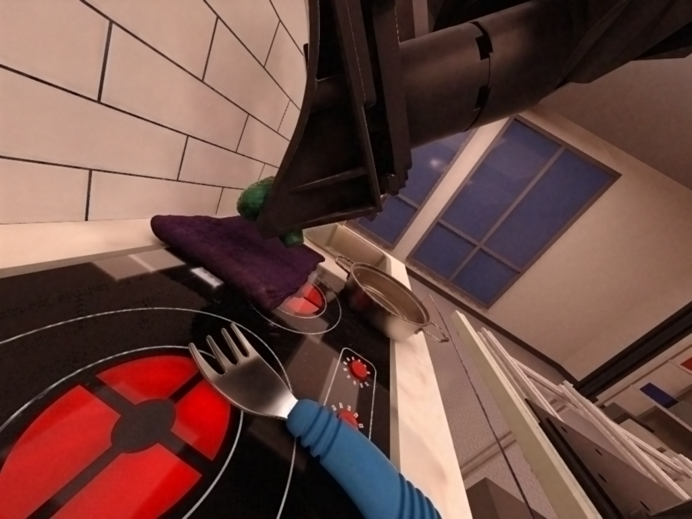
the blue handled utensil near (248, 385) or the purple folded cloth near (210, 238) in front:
the blue handled utensil
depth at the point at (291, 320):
14 cm
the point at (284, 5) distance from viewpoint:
16 cm
